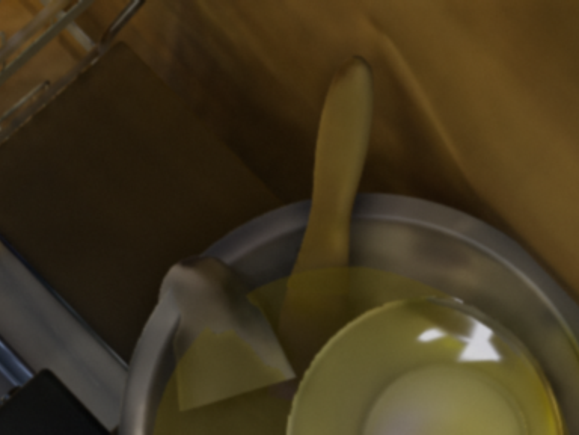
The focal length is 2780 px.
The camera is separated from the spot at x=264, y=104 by 113.5cm.
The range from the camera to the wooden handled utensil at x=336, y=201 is 98.7cm.
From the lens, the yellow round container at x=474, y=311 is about 99.7cm away.
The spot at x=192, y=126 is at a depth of 106.2cm.
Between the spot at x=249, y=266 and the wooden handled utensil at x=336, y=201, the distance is 4.3cm.
